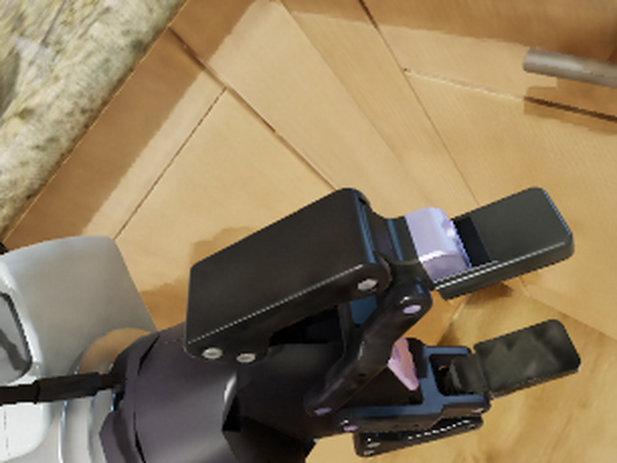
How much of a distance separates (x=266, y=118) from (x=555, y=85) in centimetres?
23.7

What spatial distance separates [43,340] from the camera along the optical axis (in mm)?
177

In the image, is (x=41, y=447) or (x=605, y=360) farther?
(x=605, y=360)

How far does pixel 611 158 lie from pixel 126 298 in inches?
11.62

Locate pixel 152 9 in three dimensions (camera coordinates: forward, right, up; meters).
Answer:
(0.297, -0.095, 0.136)

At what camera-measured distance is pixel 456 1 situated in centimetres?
25.5

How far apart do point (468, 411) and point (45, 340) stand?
0.16 meters

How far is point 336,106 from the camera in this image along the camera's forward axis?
0.47 metres

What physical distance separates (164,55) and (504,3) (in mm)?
228

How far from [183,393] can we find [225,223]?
0.28 meters

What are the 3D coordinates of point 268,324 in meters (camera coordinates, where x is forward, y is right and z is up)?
(0.126, -0.010, -0.023)

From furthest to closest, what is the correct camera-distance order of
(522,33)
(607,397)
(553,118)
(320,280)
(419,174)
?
1. (607,397)
2. (419,174)
3. (553,118)
4. (522,33)
5. (320,280)

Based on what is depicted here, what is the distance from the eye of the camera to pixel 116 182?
36.0 cm

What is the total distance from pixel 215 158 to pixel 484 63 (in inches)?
8.77

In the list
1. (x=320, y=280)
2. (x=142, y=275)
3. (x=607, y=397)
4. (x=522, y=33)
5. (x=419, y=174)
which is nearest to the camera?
(x=320, y=280)

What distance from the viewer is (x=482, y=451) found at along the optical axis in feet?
2.79

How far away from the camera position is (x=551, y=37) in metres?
0.24

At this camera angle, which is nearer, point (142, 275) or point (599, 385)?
point (142, 275)

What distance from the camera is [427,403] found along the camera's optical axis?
0.628 ft

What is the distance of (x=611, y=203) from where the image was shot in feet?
1.15

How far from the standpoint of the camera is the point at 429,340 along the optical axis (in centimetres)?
83.9

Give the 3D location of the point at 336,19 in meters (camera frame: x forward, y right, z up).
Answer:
(0.357, 0.022, 0.159)

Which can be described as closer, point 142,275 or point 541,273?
point 142,275
